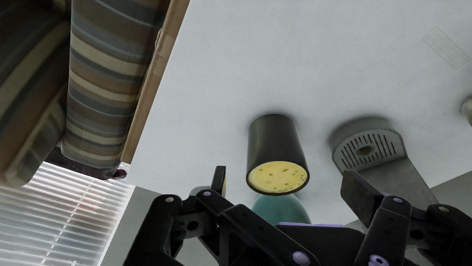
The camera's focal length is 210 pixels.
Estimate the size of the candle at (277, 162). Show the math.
True span: about 12.9 cm
Edge pixels: (277, 113), (277, 196)
Apparent span = 196 - 113 = 83 px
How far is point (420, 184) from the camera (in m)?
0.326
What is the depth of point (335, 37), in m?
0.262
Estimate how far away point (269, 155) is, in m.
0.278
